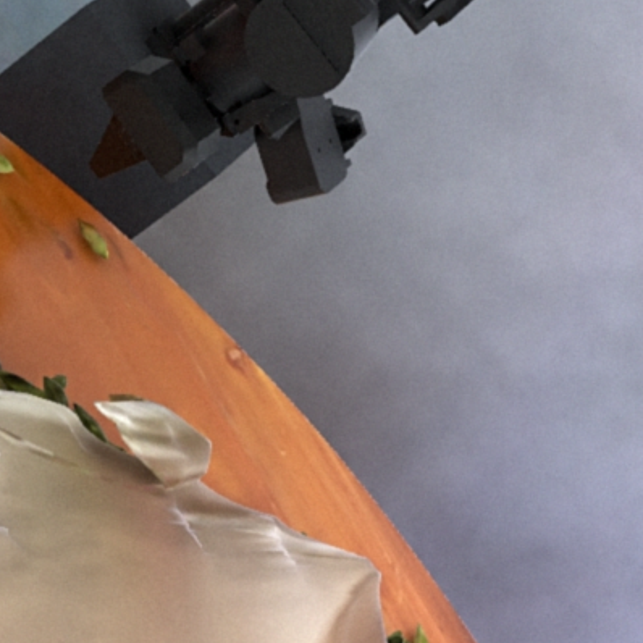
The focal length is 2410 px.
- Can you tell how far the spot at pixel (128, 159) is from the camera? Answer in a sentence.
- In this image, the depth of the spot at pixel (128, 159) is roughly 135.3 centimeters.
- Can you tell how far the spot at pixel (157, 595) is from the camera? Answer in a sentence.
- In this image, the depth of the spot at pixel (157, 595) is roughly 103.4 centimeters.
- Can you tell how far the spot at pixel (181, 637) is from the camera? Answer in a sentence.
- In this image, the depth of the spot at pixel (181, 637) is roughly 103.1 centimeters.
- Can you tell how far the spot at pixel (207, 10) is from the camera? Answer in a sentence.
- In this image, the depth of the spot at pixel (207, 10) is roughly 161.0 centimeters.
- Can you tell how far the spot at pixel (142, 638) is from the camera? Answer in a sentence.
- In this image, the depth of the spot at pixel (142, 638) is roughly 101.4 centimeters.
